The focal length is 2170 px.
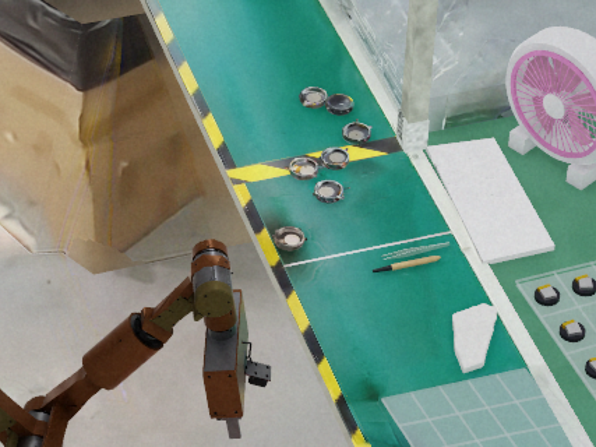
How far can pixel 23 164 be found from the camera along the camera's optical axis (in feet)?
14.33

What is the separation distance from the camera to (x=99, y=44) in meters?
4.07

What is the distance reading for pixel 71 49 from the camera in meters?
4.08

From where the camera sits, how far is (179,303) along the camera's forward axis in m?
2.73

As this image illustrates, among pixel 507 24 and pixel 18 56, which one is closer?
pixel 507 24

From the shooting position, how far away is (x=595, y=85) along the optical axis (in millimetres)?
3416

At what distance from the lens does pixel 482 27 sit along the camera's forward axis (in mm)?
3741

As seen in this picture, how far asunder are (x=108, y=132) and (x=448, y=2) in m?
0.81

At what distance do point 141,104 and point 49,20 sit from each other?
249 mm

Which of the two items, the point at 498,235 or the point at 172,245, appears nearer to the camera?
the point at 498,235

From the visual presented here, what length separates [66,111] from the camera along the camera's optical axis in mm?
4190

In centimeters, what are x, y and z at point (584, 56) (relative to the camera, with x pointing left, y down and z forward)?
(-45.1, -26.3, 341.7)

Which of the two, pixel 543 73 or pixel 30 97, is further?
pixel 30 97

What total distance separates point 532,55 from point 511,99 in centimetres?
11.8

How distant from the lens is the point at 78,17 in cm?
455.0

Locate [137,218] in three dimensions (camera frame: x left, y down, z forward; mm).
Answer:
(325, -10, 4392)

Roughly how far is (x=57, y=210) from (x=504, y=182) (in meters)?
1.20
